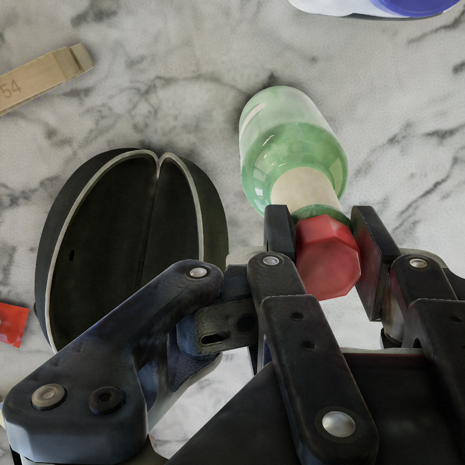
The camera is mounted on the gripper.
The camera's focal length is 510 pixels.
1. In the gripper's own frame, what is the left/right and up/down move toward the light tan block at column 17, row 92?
13.8 centimeters left, 2.6 centimeters up
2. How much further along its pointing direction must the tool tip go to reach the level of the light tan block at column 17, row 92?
10.5 centimeters
